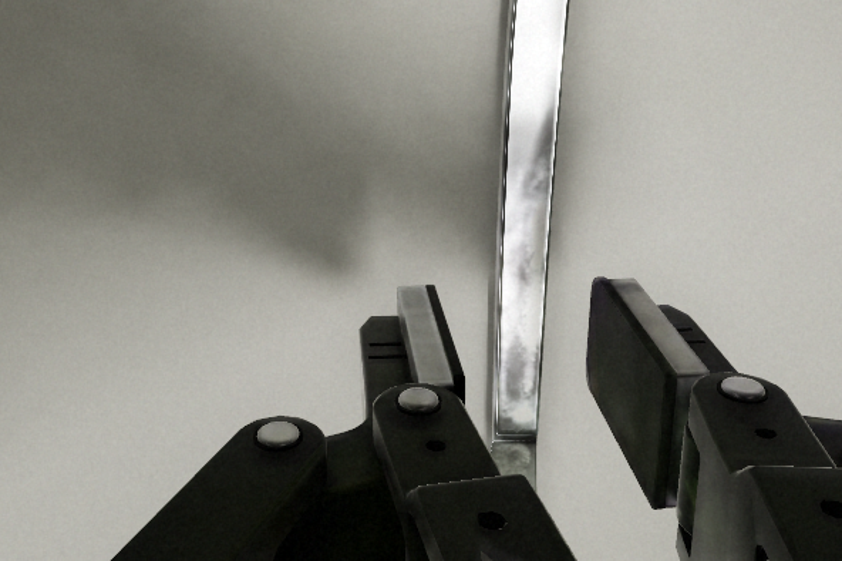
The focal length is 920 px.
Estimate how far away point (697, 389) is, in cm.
11.9
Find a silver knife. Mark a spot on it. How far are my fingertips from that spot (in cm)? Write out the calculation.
Where the fingertips would meet: pixel (510, 335), depth ≈ 16.5 cm
Silver knife: pixel (514, 402), depth ≈ 19.9 cm
Forward = object depth - fingertip depth = 19.9 - 16.5 = 3.4 cm
Right of the fingertips ≈ 0.8 cm
Down from the fingertips ≈ 1.9 cm
Straight-line distance = √(forward² + right² + down²) = √(3.4² + 0.8² + 1.9²) = 4.0 cm
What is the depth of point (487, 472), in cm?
10.4
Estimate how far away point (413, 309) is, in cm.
15.0
